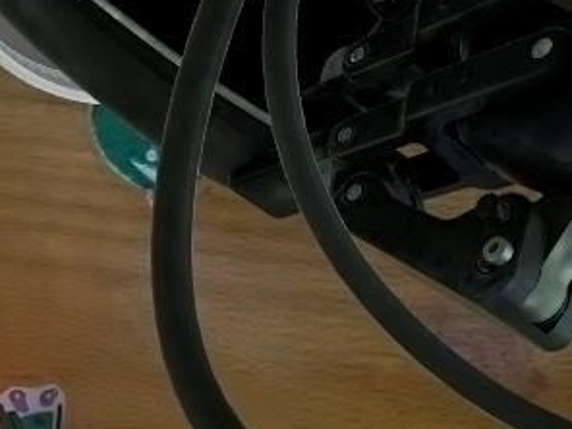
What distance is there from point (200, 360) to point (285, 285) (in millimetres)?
336

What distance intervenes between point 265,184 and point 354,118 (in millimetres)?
38

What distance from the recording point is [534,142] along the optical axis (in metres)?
0.245

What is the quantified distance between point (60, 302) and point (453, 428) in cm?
16.3

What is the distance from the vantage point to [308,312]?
47.1cm

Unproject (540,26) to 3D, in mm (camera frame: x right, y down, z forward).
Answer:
(54, -40, 261)

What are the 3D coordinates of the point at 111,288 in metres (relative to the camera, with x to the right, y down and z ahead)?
(-0.071, 0.030, 0.475)

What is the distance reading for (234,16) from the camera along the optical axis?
0.150 metres

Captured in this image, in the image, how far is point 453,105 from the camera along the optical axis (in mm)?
259

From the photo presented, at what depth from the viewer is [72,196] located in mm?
479

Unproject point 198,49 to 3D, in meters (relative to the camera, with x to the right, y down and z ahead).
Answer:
(-0.011, -0.021, 0.148)

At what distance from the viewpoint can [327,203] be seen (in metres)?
0.162

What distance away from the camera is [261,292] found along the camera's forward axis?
0.472 metres

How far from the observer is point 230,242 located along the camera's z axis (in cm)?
47.4

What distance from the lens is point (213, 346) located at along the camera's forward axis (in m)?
0.471

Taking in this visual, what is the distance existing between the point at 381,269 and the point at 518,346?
60 millimetres
